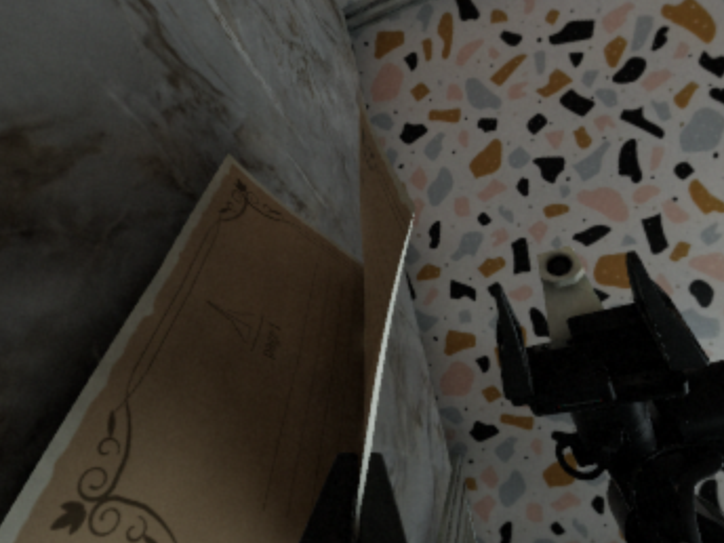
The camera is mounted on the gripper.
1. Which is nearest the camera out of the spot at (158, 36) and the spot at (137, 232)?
Measured from the camera, the closer of the spot at (158, 36) and the spot at (137, 232) is the spot at (137, 232).
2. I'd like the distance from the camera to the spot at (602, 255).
The camera is separated from the spot at (602, 255) by 60.2 cm.
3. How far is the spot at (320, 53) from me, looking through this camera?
The spot at (320, 53) sits 46.0 cm from the camera.
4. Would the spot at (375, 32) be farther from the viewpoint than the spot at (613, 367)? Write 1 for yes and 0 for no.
1
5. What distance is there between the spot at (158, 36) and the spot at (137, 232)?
A string stretched from the spot at (158, 36) to the spot at (137, 232) would measure 11.4 cm.
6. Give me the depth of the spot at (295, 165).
From where the picture was taken, the spot at (295, 165) is about 33.6 cm away.
